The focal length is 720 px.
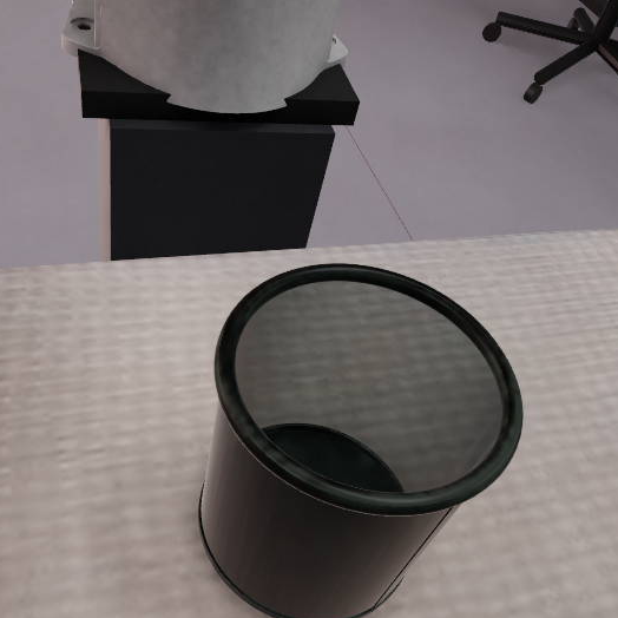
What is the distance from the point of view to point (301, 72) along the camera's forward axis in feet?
1.48

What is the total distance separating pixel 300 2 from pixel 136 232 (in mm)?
178

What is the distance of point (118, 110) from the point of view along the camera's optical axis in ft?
1.40

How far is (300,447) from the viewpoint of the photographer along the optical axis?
291 millimetres

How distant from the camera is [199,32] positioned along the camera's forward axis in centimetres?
40.6

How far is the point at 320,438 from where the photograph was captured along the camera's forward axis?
296 millimetres

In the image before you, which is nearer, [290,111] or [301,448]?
[301,448]

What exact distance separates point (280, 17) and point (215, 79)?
0.166 ft

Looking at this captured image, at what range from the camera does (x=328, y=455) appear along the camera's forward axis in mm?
291

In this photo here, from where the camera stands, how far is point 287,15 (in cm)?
41.9

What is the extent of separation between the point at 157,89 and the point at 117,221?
0.09m

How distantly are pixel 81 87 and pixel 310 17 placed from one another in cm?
14.1

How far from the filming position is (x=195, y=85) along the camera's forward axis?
42.3 cm

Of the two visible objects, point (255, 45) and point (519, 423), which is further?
point (255, 45)

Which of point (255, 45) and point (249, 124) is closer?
point (255, 45)

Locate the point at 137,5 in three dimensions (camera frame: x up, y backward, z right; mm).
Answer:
(171, -409, -97)

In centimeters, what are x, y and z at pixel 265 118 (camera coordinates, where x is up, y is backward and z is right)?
(11.9, -45.5, -2.7)
